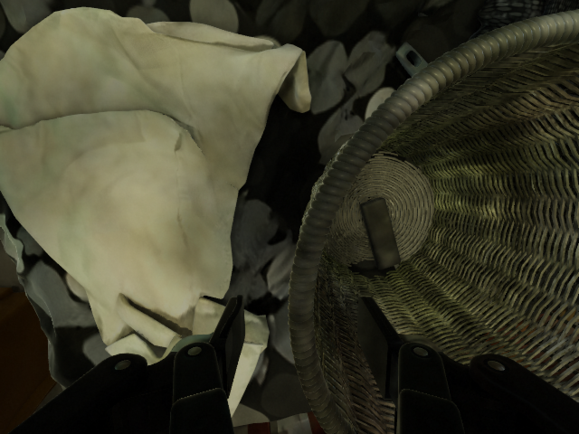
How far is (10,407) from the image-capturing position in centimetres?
92.5

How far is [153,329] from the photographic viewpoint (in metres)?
0.338

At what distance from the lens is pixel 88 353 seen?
387mm

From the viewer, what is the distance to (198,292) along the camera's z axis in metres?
0.351

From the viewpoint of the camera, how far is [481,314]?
291 millimetres

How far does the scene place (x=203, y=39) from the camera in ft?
0.905

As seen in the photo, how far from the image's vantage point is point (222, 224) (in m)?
0.338

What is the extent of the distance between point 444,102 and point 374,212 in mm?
186

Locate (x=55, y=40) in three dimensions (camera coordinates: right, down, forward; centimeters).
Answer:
(-24.1, -18.2, 27.5)

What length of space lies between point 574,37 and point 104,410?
0.708 feet

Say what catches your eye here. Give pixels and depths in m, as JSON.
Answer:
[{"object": "cream cloth", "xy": [169, 104], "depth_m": 0.296}, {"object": "dark case", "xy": [385, 239], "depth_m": 0.380}, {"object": "wicker basket", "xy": [324, 299], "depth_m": 0.263}]

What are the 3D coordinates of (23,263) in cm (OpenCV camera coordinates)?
(-34.3, 6.0, 34.4)

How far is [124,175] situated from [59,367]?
306 mm

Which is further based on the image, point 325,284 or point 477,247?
point 477,247

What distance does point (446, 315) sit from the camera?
31.5cm

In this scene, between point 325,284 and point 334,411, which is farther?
point 325,284

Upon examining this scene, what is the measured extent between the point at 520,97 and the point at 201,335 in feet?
0.860

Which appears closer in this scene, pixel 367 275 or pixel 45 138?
pixel 45 138
